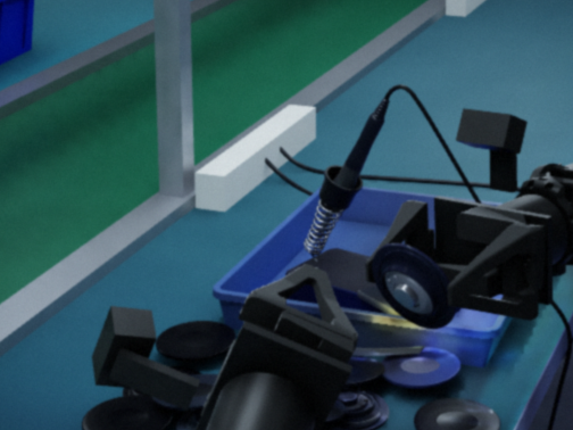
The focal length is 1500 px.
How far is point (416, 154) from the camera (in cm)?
188.9
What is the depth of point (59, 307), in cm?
142.3
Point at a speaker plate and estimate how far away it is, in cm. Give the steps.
Location: (407, 267)
Edge pixels: (378, 250), (450, 321)
Apparent size = √((450 − 378)² + (321 − 250)²) = 101 px
Real size ≈ 7.0 cm
Distance = focal length × real size ÷ apparent size = 1500 × 7.0 ÷ 101 = 104.0 cm
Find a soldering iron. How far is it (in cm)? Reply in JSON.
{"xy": [370, 127], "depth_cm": 137.2}
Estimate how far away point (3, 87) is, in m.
2.185
